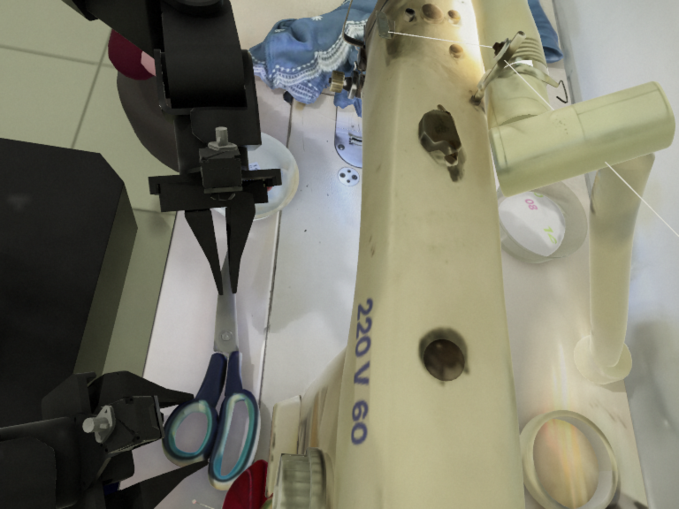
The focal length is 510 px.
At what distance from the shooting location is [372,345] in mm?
297

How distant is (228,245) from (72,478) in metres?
0.209

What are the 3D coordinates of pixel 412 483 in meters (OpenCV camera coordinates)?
(0.036, 0.114, 0.255)

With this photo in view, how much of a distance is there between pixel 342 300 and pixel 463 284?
228mm

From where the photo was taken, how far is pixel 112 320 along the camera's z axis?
1128 millimetres

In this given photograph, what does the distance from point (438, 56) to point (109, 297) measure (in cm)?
91.8

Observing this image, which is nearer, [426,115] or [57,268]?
[426,115]

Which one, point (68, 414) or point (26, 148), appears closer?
point (68, 414)

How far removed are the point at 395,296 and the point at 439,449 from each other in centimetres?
8.5

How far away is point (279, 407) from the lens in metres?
0.393

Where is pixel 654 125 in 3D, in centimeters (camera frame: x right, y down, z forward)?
(17.8, -7.3, 29.0)

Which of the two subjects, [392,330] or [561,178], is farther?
[561,178]

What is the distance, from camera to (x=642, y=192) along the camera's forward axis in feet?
1.114

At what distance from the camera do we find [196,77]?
1.287 feet

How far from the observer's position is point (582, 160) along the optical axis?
30.7 cm

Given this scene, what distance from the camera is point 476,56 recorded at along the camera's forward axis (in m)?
0.391

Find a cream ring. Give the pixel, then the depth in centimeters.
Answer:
[586,428], 50.4 centimeters

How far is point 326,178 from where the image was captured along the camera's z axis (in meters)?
0.576
